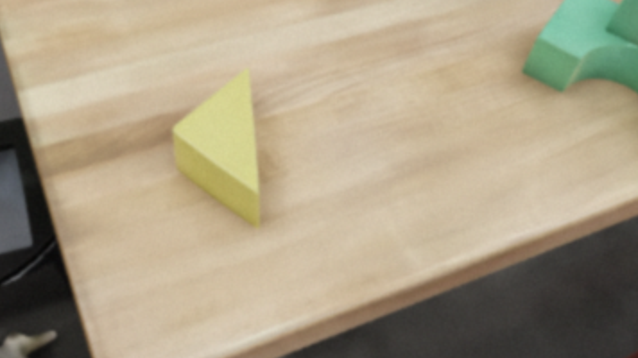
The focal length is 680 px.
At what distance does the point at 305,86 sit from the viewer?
1.681ft

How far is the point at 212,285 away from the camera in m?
0.417

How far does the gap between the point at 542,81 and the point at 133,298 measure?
0.342 meters

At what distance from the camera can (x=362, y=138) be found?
0.488 meters

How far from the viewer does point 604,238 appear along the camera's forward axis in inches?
64.05

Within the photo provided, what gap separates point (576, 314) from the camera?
1506mm

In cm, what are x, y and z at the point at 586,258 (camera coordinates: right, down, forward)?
(64.0, 19.1, 159.2)

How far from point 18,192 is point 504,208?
3.027ft

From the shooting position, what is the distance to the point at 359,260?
1.419ft

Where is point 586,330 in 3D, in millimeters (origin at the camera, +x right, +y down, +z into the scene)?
(602, 340, 1485)

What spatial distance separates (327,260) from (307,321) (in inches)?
1.71

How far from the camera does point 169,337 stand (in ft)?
1.300

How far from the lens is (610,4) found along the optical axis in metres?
0.529

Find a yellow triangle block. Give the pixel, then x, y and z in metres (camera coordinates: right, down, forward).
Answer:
[228, 179], at (-0.055, 0.001, 0.422)

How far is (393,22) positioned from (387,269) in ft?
0.734
